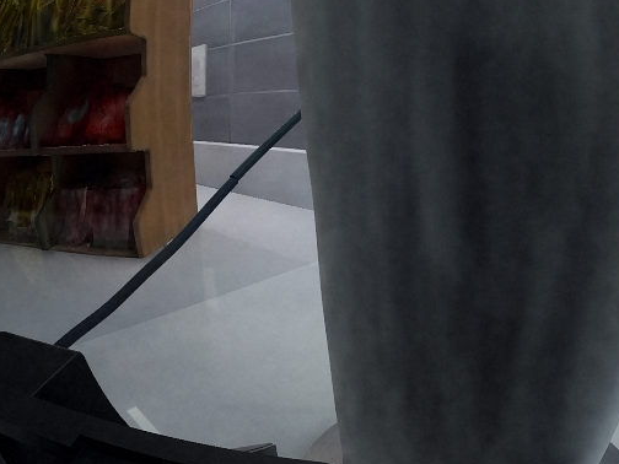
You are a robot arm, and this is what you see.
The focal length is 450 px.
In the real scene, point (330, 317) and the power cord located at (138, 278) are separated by 23.5 cm, point to point.
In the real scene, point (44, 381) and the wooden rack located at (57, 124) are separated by 56.1 cm, point to point.
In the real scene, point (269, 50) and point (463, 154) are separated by 79.1 cm, point to point.
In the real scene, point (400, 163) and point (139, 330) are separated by 34.1 cm, point to point.
